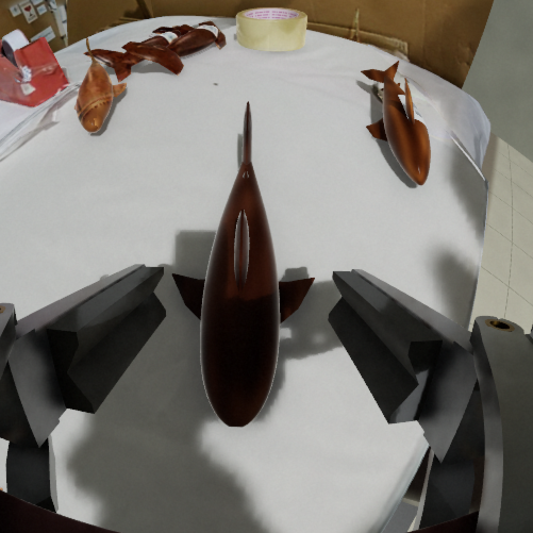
Give the fingertip-relative position of the brown wooden shark @ (414, 138), gripper frame. [cm] The brown wooden shark @ (414, 138) is 12.6 cm right, 9.1 cm up and 10.5 cm forward.
Which one is the hand closer to, the clear packing tape roll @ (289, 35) or the dark brown wooden shark @ (239, 273)? Closer one's the dark brown wooden shark.
Looking down the gripper's axis, how far ahead of the tips is the spot at (242, 246)? [cm] Approx. 0.9 cm.
Which way should the end effector shift to line up with the small brown wooden shark @ (89, 105), left or right? For the small brown wooden shark @ (89, 105), it's left.
how much sideways and how much vertical for the gripper to target the spot at (242, 246)
[cm] 0.3 cm left and 1.5 cm up to line up with the spot at (242, 246).
how much do we translate the arm in the plane perpendicular to the gripper's axis to target the spot at (198, 44)
[cm] Translate 7.1 cm left and 26.3 cm up.
Left or right: where is the spot at (284, 286) relative to the jaws? right
How much more must the gripper move forward for its fingers to be level with the small brown wooden shark @ (89, 105)? [cm] 14.8 cm ahead.
